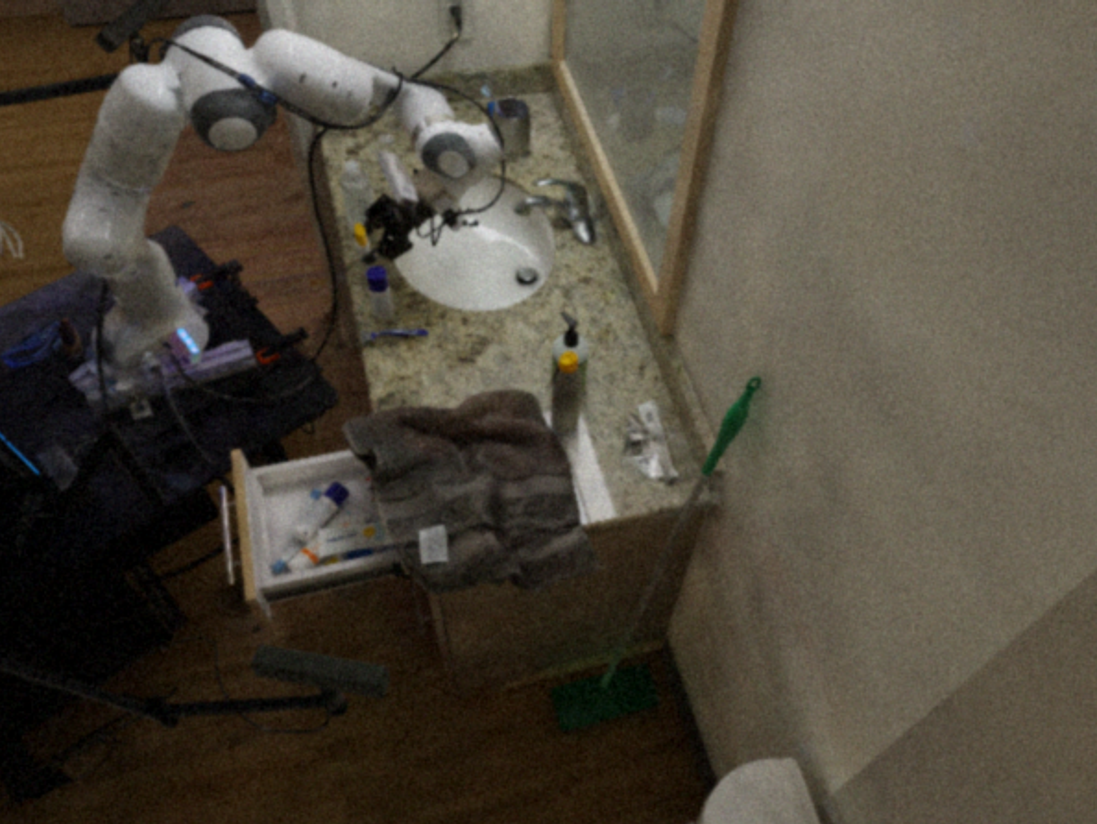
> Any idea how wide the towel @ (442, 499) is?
about 34 centimetres
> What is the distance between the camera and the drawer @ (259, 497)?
about 169 centimetres
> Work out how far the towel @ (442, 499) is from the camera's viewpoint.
about 158 centimetres
